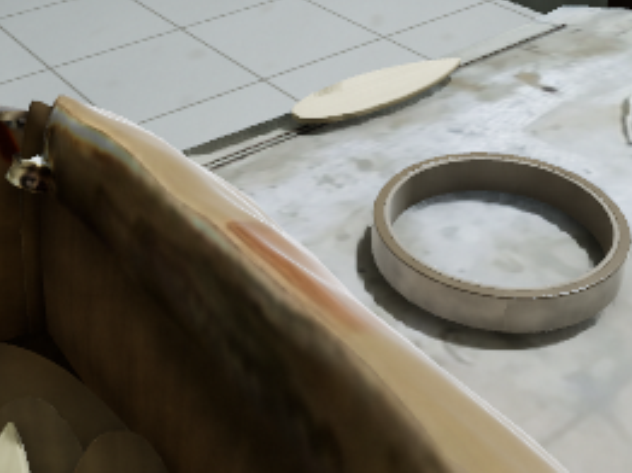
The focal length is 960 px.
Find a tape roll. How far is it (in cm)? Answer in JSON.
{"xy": [416, 189], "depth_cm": 40.4}
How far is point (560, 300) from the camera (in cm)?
33.1
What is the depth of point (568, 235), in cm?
38.6
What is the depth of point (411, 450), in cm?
17.6
